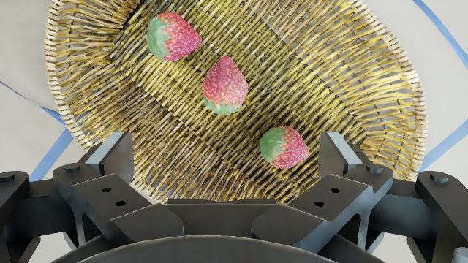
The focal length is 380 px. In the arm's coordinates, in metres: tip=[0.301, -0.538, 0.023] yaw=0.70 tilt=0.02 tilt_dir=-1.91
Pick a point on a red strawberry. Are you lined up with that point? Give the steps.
Red strawberry: pixel (288, 149)
Spot straight below the gripper: (231, 97)
Error right in the image ≈ 0.041 m
Error up in the image ≈ -0.038 m
Image right, in the arm's axes = (cos(yaw), sin(yaw)) = (cos(0.70), sin(0.70)) = (0.765, 0.644)
Image up, in the arm's axes = (-sin(yaw), cos(yaw)) = (-0.644, 0.765)
Move = error right * image right + error up * image up = 0.041 * (0.765, 0.644) + (-0.038) * (-0.644, 0.765) = (0.056, -0.003) m
Target = tip + move = (0.301, -0.538) + (0.056, -0.003) = (0.357, -0.541) m
Length of the move = sqrt(0.056^2 + (-0.003)^2) = 0.056 m
Lined up (within 0.02 m)? 0.056 >= 0.02, so no
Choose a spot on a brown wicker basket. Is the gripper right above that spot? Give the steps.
Brown wicker basket: pixel (123, 66)
Spot straight below the gripper: (231, 97)
Error right in the image ≈ -0.079 m
Error up in the image ≈ 0.016 m
Image right, in the arm's axes = (cos(yaw), sin(yaw)) = (cos(0.70), sin(0.70)) = (0.765, 0.644)
Image up, in the arm's axes = (-sin(yaw), cos(yaw)) = (-0.644, 0.765)
Move = error right * image right + error up * image up = -0.079 * (0.765, 0.644) + 0.016 * (-0.644, 0.765) = (-0.071, -0.039) m
Target = tip + move = (0.301, -0.538) + (-0.071, -0.039) = (0.230, -0.577) m
Length of the move = sqrt((-0.071)^2 + (-0.039)^2) = 0.081 m
Lined up (within 0.02 m)? 0.081 >= 0.02, so no
